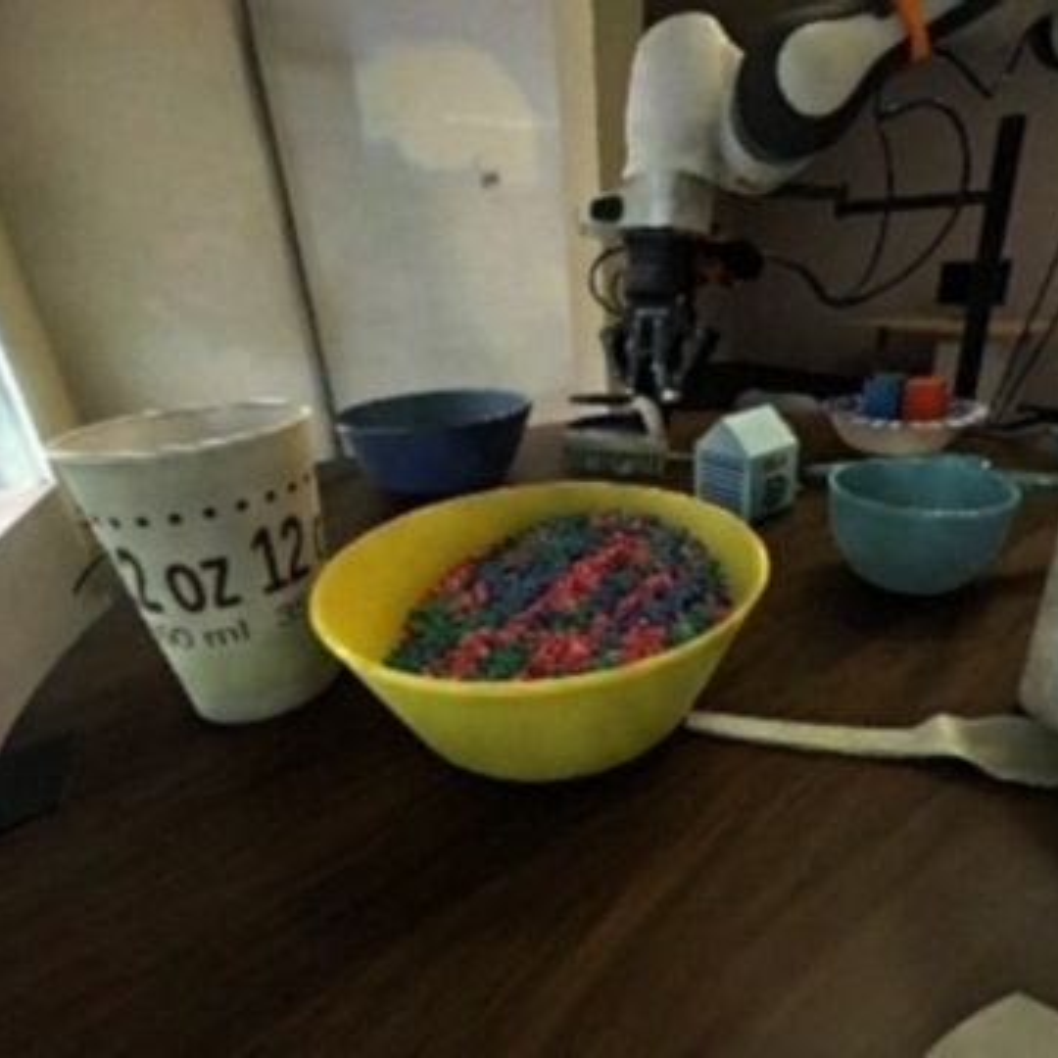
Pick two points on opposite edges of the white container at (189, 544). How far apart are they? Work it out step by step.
Physical span ≈ 13.7 cm
Edges: (173, 408), (210, 719)
Span in pixels = √((210 - 173)² + (719 - 408)²) = 313 px
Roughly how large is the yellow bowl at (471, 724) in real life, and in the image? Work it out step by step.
Physical span ≈ 14.2 cm
Edges: (314, 631), (736, 631)
Span in pixels = 736 - 314 = 422 px
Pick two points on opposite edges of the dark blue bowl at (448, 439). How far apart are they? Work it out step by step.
Physical span ≈ 14.0 cm
Edges: (350, 449), (522, 435)
Span in pixels = √((522 - 350)² + (449 - 435)²) = 173 px
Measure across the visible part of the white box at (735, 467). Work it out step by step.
Physical span ≈ 6.8 cm
Edges: (696, 467), (795, 467)
Span in pixels = 795 - 696 = 99 px
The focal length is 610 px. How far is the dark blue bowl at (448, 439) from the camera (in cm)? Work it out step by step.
Distance from the camera = focal length × physical span / span in pixels = 610 × 14.0 / 173 = 49.4 cm
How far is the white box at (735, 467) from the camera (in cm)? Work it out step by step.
Distance from the camera = focal length × physical span / span in pixels = 610 × 6.8 / 99 = 41.9 cm
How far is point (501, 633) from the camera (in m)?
0.247
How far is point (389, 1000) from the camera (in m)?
0.156
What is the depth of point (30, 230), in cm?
141.5
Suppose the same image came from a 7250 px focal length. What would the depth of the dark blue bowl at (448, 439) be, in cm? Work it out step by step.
Distance from the camera = focal length × physical span / span in pixels = 7250 × 14.0 / 173 = 586.7 cm
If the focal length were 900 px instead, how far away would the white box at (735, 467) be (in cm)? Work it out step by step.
Distance from the camera = focal length × physical span / span in pixels = 900 × 6.8 / 99 = 61.8 cm
